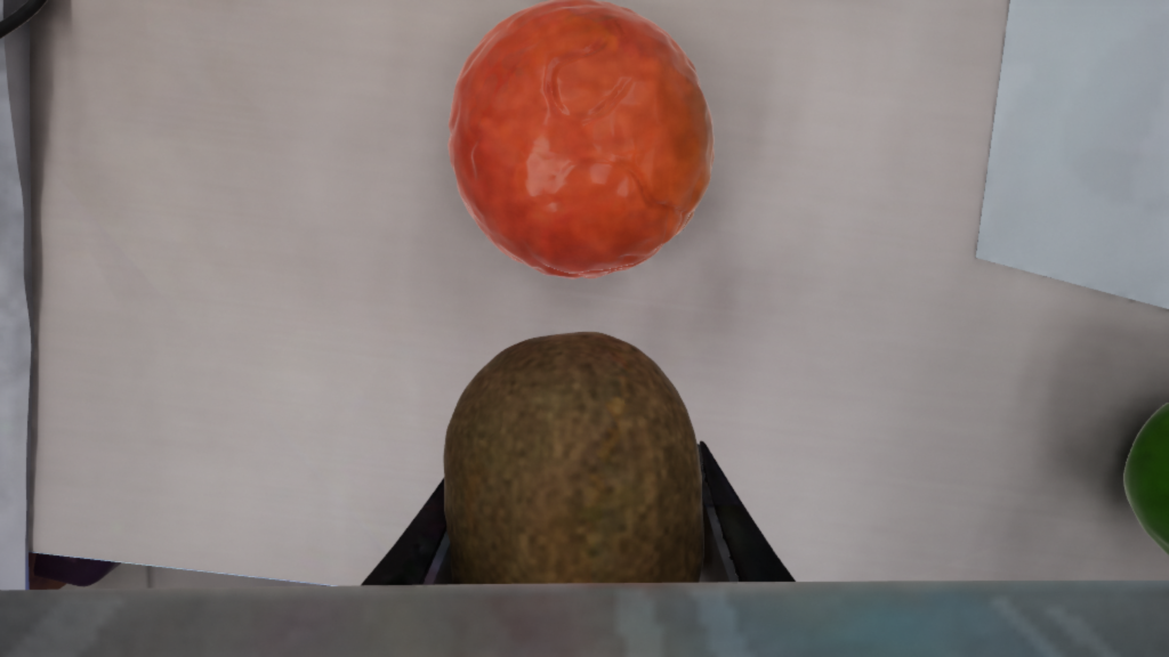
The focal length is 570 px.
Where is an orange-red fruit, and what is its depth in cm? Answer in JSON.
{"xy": [567, 139], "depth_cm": 13.1}
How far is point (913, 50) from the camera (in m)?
0.197
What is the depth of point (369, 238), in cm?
21.2
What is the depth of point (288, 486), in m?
0.233
